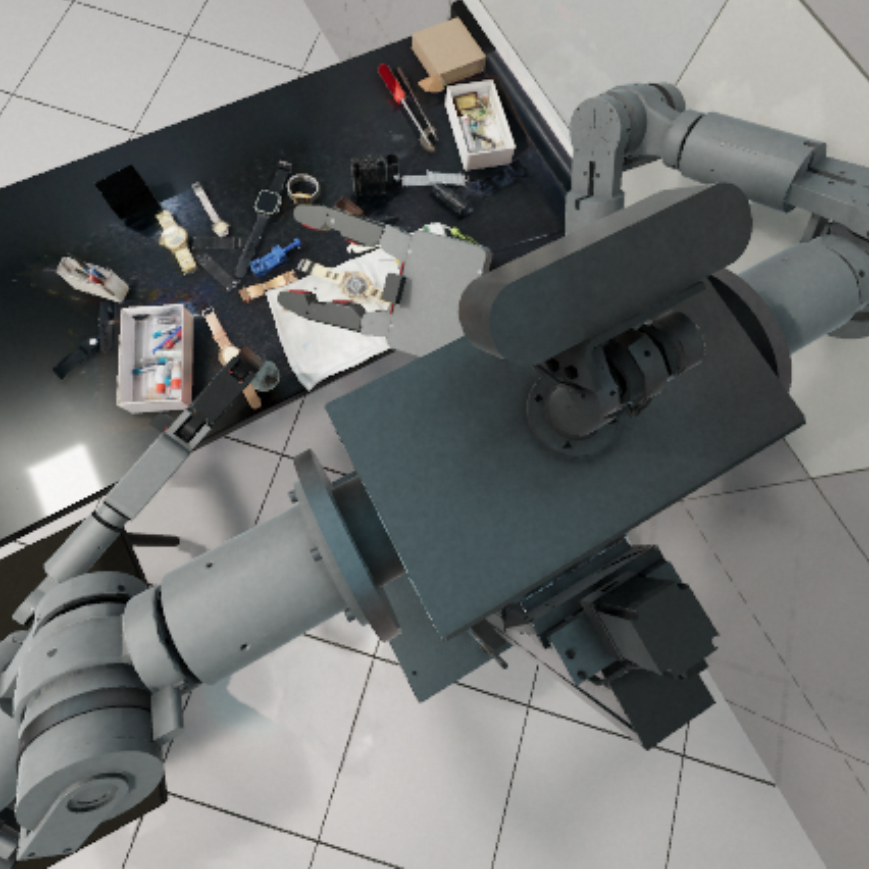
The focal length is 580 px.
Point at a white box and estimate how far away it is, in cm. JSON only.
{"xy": [472, 160], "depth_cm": 114.2}
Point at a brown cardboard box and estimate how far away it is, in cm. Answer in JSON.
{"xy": [441, 41], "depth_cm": 120.9}
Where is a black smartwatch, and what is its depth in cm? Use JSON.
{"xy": [270, 196], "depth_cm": 110.6}
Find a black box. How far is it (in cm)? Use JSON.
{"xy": [135, 202], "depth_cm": 104.5}
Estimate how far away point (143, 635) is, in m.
0.417
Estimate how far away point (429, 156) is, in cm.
117.5
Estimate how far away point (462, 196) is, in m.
1.154
